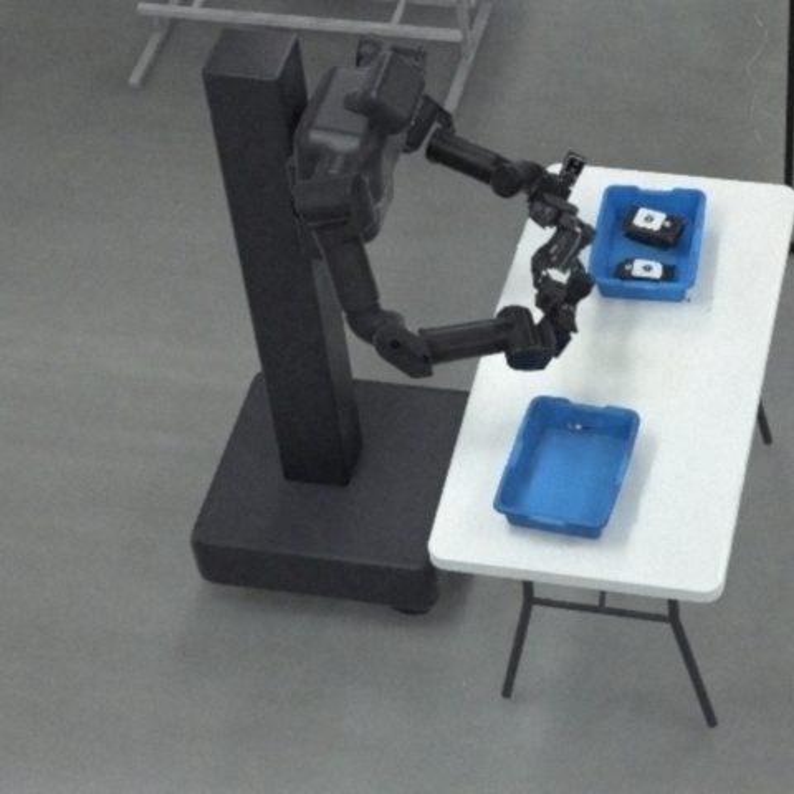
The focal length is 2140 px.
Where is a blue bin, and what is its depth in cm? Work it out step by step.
Location: (573, 477)
Edge pixels: (513, 447), (621, 484)
Span in pixels = sqrt((621 - 513)**2 + (484 - 447)**2) = 114 px
Physical span ~ 24.5 cm
Distance from the camera = focal length * physical span / span in pixels = 2140 * 24.5 / 114 = 459.9 cm
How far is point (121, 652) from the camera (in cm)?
510.1
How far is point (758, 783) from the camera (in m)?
4.800
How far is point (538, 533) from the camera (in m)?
4.335
